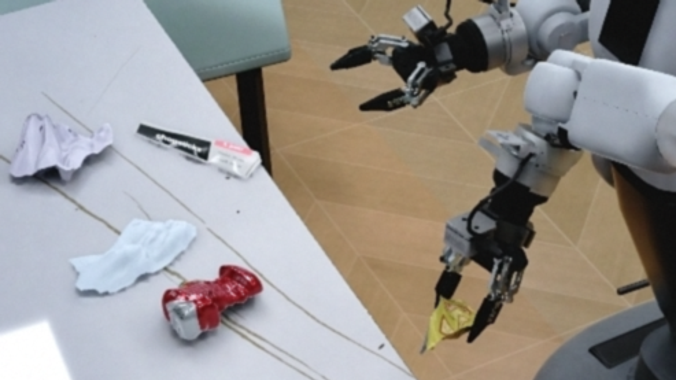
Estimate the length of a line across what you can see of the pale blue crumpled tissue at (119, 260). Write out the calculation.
Physical span ≈ 16.7 cm
Opposite edges: (77, 287), (184, 220)
Apparent span = sqrt((184 - 77)^2 + (287 - 220)^2) = 126 px
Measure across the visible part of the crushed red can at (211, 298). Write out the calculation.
Physical span ≈ 11.9 cm
Opposite edges: (167, 319), (257, 277)
Apparent span = sqrt((257 - 167)^2 + (319 - 277)^2) = 99 px
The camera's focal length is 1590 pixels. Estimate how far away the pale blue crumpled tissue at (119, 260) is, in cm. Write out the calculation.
Depth = focal length * physical span / apparent span = 1590 * 16.7 / 126 = 210.7 cm
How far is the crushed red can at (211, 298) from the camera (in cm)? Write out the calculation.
Depth = focal length * physical span / apparent span = 1590 * 11.9 / 99 = 191.1 cm
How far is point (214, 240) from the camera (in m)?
2.031
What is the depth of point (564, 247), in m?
3.182
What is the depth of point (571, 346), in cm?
258.6
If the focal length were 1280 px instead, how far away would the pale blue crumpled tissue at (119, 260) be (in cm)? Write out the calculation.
Depth = focal length * physical span / apparent span = 1280 * 16.7 / 126 = 169.7 cm
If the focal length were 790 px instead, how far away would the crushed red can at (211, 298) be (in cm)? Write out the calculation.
Depth = focal length * physical span / apparent span = 790 * 11.9 / 99 = 95.0 cm
